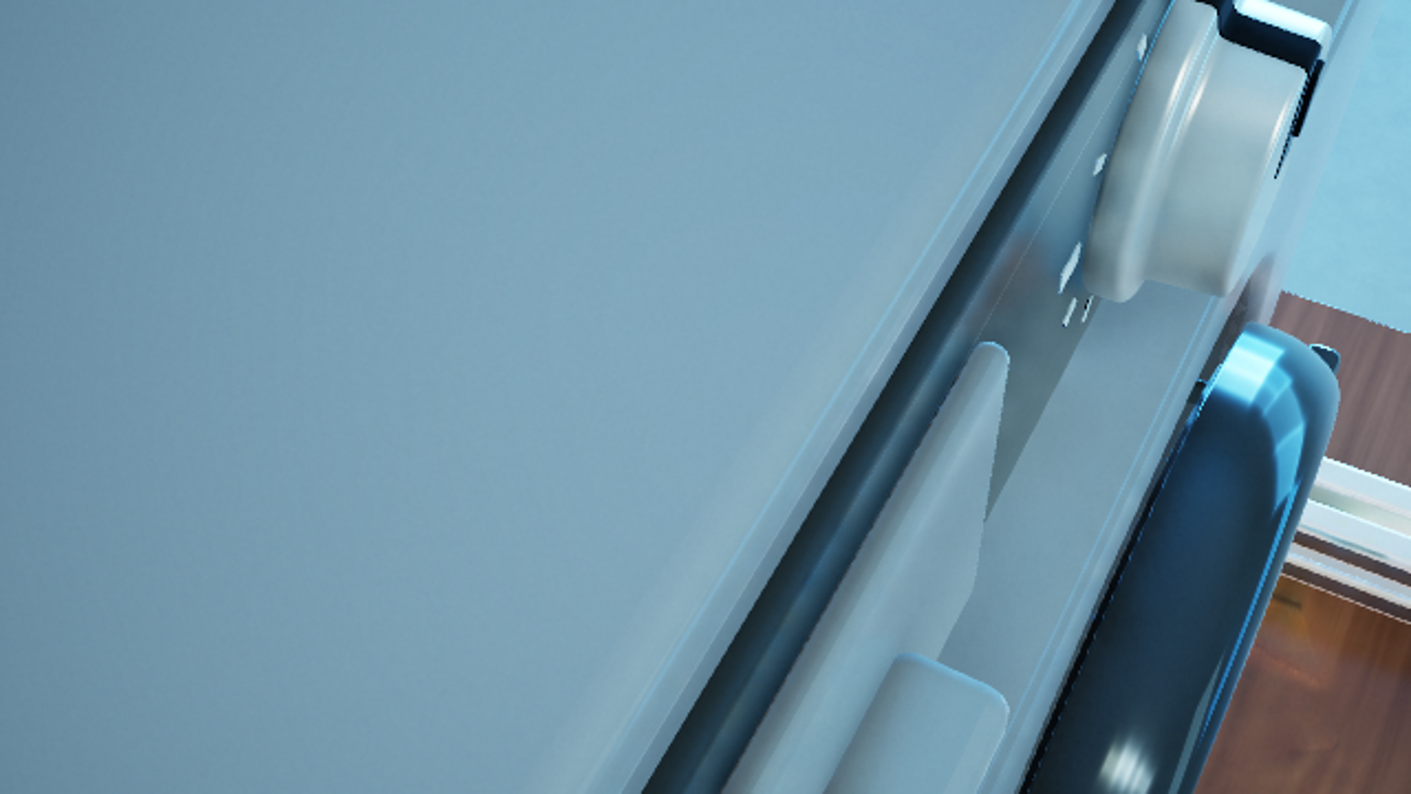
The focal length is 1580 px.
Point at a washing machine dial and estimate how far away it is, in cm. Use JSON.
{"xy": [1171, 162], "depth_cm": 20.4}
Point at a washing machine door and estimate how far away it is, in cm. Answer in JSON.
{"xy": [1129, 682], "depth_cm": 27.2}
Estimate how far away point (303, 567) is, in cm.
12.2
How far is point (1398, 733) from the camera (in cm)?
62.2
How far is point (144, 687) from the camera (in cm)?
11.7
